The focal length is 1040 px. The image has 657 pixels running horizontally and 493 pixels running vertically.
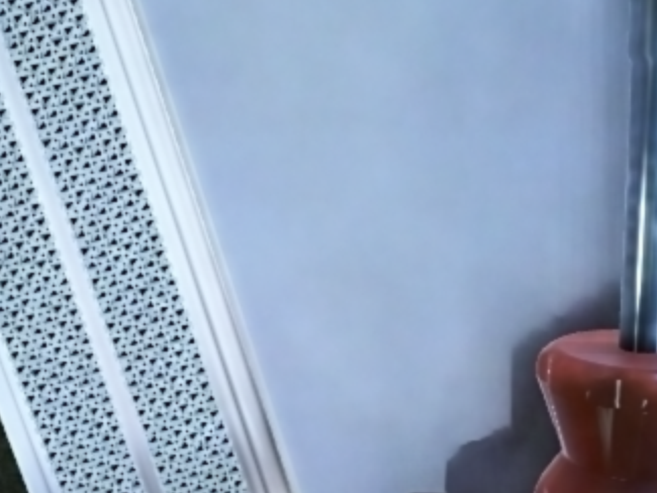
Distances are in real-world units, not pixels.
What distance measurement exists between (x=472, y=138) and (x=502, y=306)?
0.03 meters

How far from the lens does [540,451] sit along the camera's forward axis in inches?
6.54

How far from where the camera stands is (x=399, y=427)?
165 mm

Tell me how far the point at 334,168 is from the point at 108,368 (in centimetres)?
20.1

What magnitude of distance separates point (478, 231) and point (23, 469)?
23.3 cm

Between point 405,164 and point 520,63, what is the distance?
0.076 ft

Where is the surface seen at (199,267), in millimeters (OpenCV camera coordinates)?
(-41, 7, 332)

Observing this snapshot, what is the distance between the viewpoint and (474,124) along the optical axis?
0.16 metres

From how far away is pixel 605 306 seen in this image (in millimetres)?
162

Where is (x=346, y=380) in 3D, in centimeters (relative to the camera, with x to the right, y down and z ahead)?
(0.3, 2.1, 16.4)

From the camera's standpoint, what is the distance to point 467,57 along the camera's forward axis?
0.15 m

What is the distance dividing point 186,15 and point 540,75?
0.175 feet

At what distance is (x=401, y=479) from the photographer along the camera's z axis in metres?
0.17

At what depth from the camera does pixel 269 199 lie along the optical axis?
0.16 metres

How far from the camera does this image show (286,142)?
0.16m

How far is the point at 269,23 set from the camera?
0.503ft

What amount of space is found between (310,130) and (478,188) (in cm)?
2.7

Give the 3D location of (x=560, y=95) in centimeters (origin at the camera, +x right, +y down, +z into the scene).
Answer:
(3.5, -2.3, 15.6)
